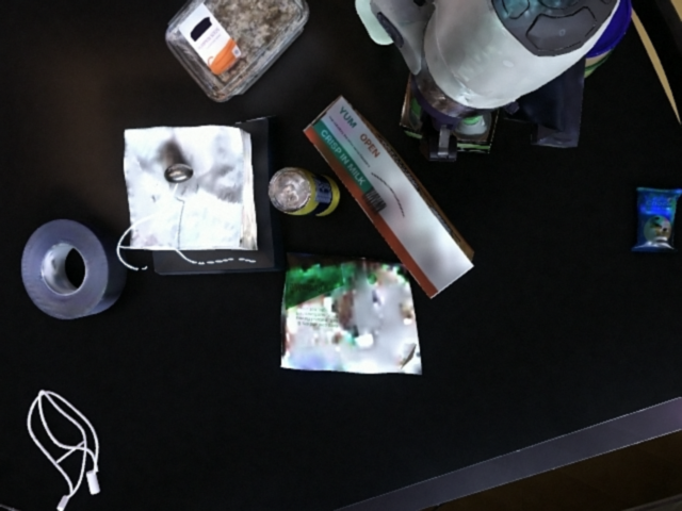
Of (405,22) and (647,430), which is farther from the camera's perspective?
(647,430)

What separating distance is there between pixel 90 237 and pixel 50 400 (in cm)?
29.6

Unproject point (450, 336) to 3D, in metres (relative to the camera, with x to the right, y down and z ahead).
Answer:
(0.153, 0.114, 0.783)

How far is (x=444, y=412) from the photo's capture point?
0.790 metres

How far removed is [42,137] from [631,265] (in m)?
0.904

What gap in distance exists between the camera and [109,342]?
2.962 ft

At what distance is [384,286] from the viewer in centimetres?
78.0

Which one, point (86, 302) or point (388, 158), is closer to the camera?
point (388, 158)

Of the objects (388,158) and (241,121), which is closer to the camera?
(388,158)

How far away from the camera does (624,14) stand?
59.9cm

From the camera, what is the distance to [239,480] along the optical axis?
0.865 meters

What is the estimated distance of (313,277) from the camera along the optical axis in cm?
80.3

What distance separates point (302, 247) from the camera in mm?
824

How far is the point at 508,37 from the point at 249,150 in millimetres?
545

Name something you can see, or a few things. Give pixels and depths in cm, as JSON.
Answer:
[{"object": "small blue wrapper", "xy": [654, 238], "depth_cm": 70.9}, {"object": "orange box", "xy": [355, 141], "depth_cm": 50.7}]

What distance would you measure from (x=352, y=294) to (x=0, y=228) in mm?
611

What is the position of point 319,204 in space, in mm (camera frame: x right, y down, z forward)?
(-28, -65, 717)

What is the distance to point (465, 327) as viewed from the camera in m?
0.778
